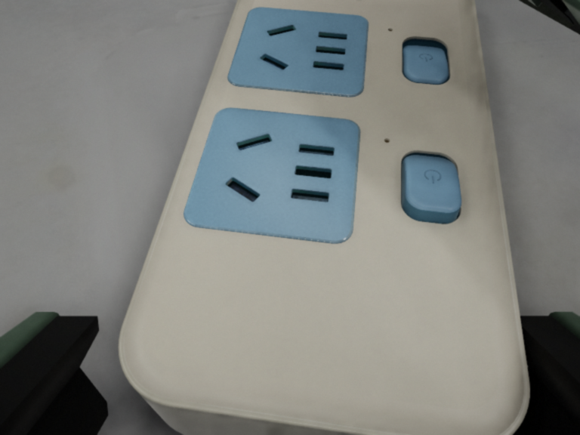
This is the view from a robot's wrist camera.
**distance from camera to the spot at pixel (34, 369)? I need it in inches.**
2.8

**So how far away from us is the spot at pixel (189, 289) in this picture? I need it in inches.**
3.3

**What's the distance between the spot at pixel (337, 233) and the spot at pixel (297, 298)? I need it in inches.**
0.6

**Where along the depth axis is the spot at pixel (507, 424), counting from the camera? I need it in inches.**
2.9

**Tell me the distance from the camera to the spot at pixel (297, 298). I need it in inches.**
3.3

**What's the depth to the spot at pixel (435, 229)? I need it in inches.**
3.6

